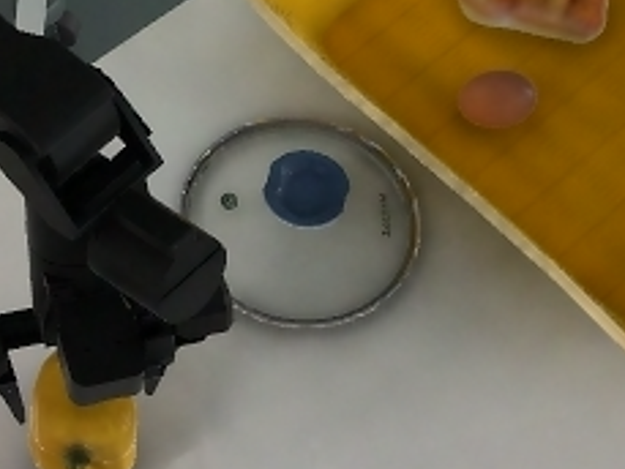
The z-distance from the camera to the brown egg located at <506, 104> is 7.0 feet.
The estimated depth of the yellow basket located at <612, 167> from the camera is 7.1 feet.
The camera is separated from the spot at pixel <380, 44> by 7.2 feet.
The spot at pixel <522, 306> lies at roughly 6.9 feet from the camera.
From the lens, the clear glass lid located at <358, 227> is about 6.9 feet away.
